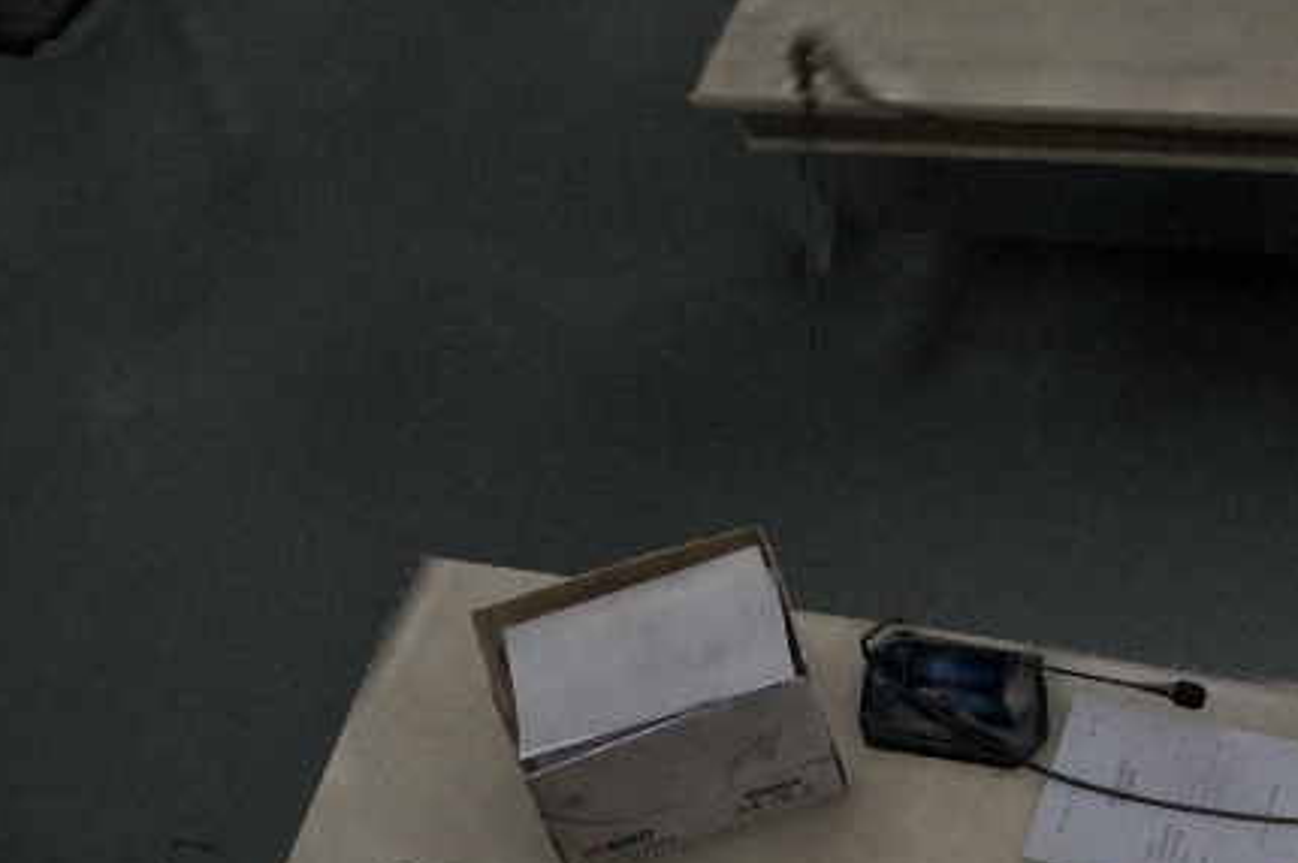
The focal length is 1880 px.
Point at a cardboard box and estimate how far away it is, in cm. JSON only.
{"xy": [641, 804], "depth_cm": 202.8}
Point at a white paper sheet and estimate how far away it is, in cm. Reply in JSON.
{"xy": [1061, 825], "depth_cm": 201.9}
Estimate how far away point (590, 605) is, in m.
2.086
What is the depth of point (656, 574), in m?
2.104
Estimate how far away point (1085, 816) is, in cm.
202.0
